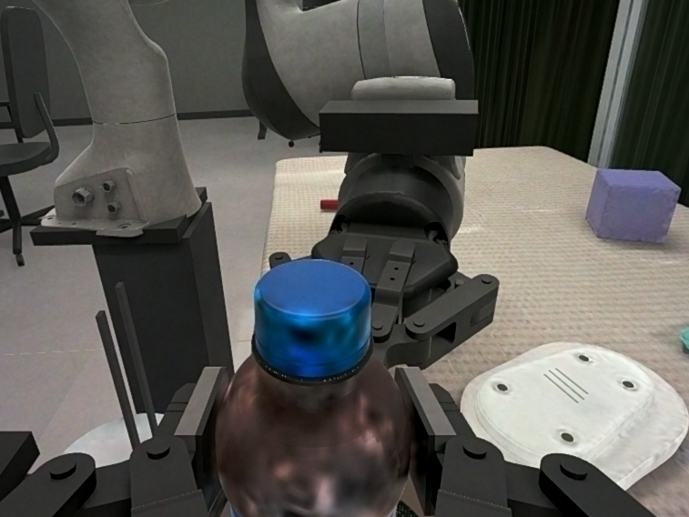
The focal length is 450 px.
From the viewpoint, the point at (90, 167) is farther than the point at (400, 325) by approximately 344 millimetres.
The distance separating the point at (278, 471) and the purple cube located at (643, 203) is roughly 589 millimetres.
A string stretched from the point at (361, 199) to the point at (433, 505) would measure 181 millimetres.
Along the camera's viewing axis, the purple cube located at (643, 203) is 558 millimetres out.
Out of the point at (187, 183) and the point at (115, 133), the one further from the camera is the point at (187, 183).
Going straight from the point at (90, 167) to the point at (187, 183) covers 127 millimetres.
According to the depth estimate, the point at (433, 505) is 114 millimetres from the camera.
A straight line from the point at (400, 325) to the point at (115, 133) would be 495 millimetres long.
